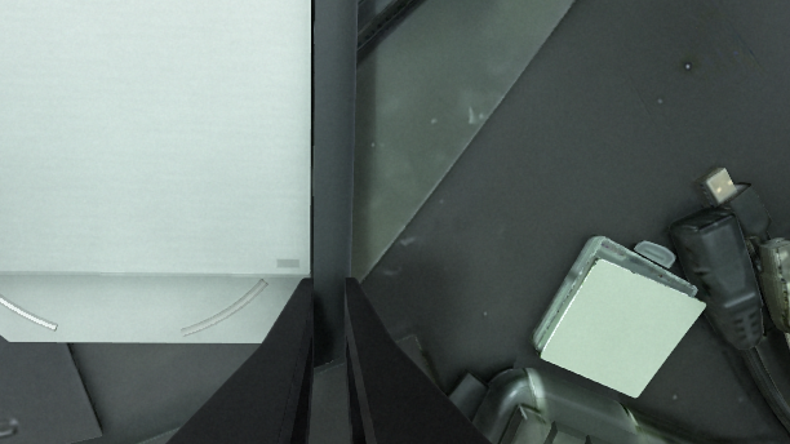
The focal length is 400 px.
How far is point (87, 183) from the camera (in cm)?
10.1
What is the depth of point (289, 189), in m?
0.10
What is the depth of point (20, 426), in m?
0.20
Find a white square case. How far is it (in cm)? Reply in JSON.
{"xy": [607, 312], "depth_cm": 18.5}
